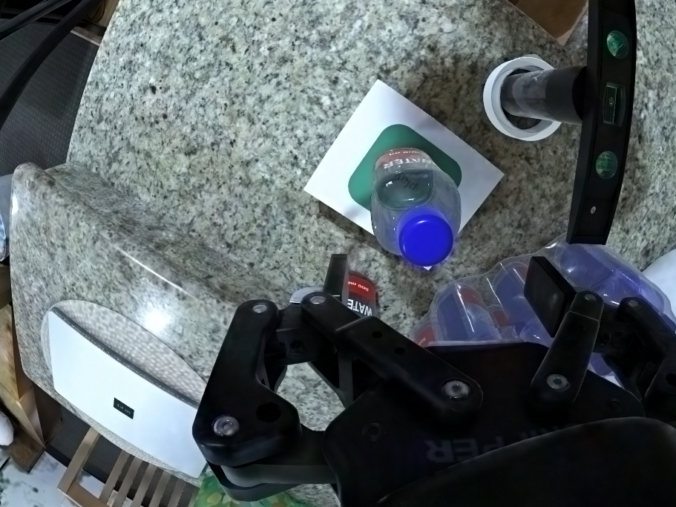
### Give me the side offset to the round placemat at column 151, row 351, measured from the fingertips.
Left 31.9 centimetres

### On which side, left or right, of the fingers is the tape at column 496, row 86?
Right

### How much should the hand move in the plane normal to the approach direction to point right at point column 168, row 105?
Left 29.8 centimetres and up 9.0 centimetres

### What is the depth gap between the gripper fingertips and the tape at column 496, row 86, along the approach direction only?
23.5 centimetres

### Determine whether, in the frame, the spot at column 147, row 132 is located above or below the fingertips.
Above

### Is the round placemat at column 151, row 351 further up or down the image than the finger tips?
Down

